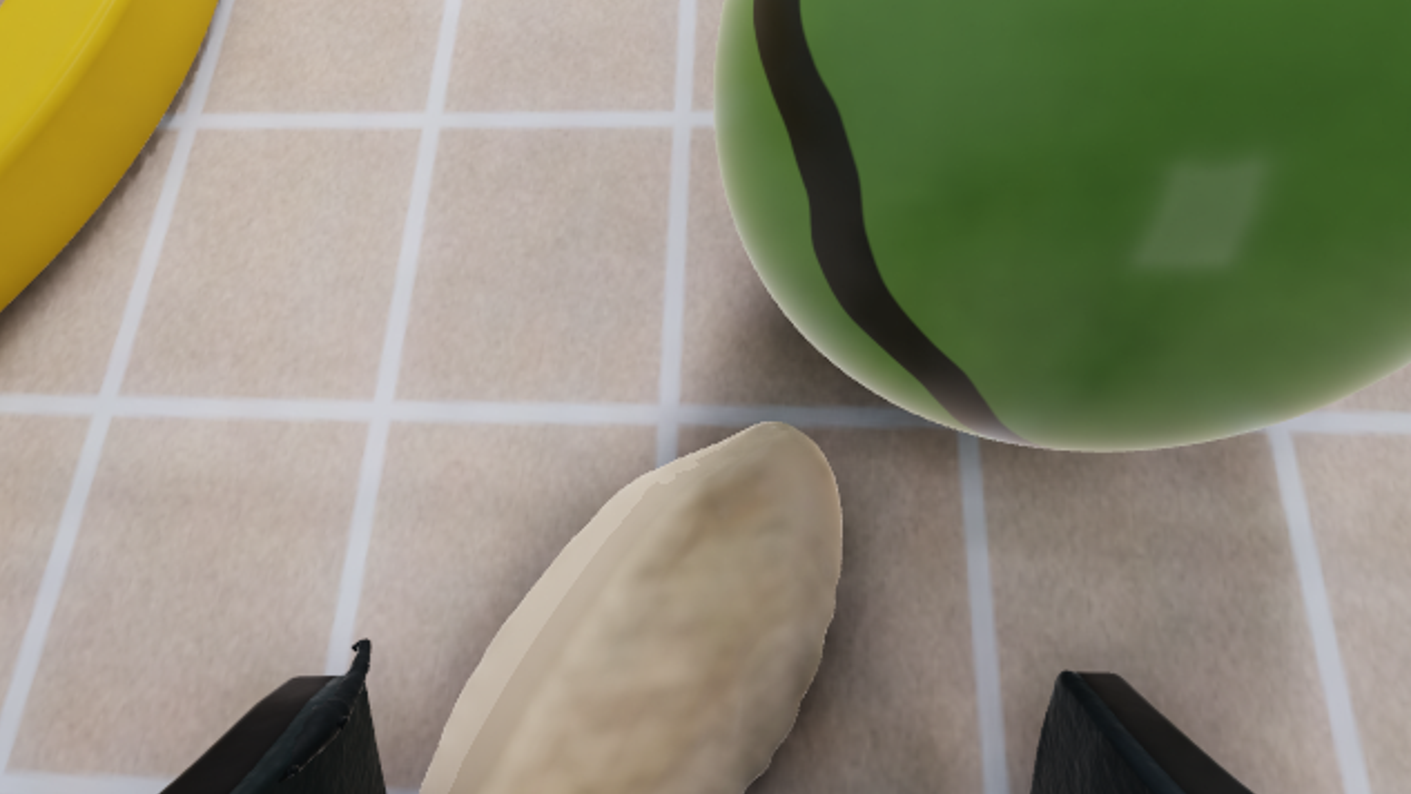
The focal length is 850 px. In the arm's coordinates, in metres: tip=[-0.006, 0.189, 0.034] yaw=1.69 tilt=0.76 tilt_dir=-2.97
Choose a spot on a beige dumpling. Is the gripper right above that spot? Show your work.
Beige dumpling: at (723, 665)
Spot straight below the gripper: (706, 739)
Error right in the image ~ 0.002 m
Error up in the image ~ 0.007 m
Image right, in the arm's axes = (cos(yaw), sin(yaw)) = (cos(1.69), sin(1.69)) = (-0.119, 0.993)
Image up, in the arm's axes = (-sin(yaw), cos(yaw)) = (-0.993, -0.119)
Move = error right * image right + error up * image up = 0.002 * (-0.119, 0.993) + 0.007 * (-0.993, -0.119) = (-0.007, 0.001) m
Target = tip + move = (-0.006, 0.189) + (-0.007, 0.001) = (-0.013, 0.190) m
Distance to move = sqrt((-0.007)**2 + 0.001**2) = 0.007 m
Lined up (within 0.02 m)? 0.007 < 0.02, so yes
